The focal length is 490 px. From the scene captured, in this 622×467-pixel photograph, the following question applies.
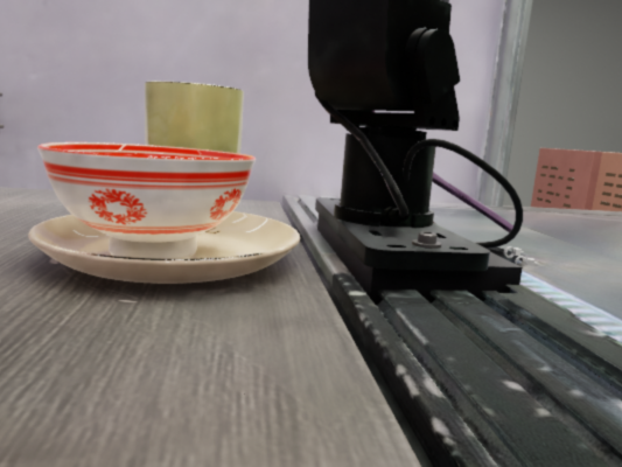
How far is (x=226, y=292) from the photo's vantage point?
0.25 meters

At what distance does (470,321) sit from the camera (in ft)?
0.73

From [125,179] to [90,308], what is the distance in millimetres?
61

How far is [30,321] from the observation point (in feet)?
0.64

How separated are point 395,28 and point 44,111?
0.49 meters

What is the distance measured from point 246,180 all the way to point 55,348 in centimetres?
13.6

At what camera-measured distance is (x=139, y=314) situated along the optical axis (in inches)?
8.27

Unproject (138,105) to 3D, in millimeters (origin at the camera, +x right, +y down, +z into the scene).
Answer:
(-215, -160, 613)

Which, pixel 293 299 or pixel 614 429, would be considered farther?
pixel 293 299

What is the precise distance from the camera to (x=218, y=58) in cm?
61.5

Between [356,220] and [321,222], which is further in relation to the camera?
[321,222]

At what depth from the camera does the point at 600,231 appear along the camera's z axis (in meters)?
0.51

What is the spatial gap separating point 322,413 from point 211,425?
3.2 centimetres

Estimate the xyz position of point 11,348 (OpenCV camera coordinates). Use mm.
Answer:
(-105, 40, 172)

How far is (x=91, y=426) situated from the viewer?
0.432 ft

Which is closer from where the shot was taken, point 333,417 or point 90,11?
point 333,417

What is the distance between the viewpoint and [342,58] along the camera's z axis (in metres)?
0.30
